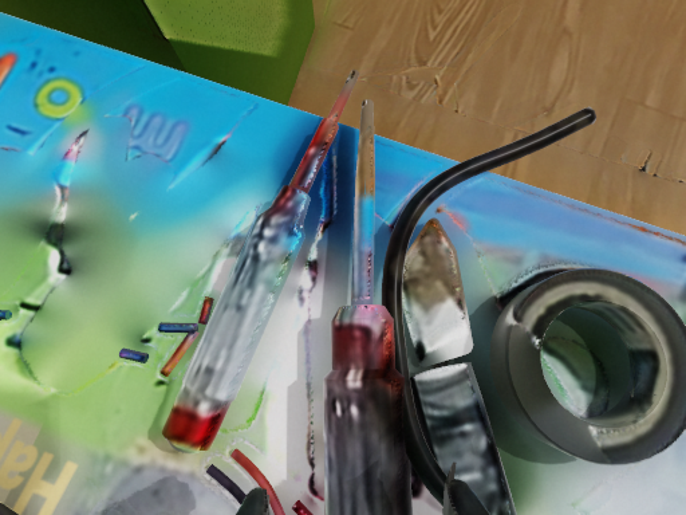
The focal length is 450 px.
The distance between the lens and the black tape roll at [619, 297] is 5.1 inches.
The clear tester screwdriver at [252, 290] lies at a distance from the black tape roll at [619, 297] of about 4.2 inches.
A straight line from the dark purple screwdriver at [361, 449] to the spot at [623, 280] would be 3.5 inches long.
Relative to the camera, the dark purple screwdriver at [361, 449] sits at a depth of 4.5 inches.
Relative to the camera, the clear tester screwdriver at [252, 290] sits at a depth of 5.2 inches.
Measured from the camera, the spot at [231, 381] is 5.1 inches away.
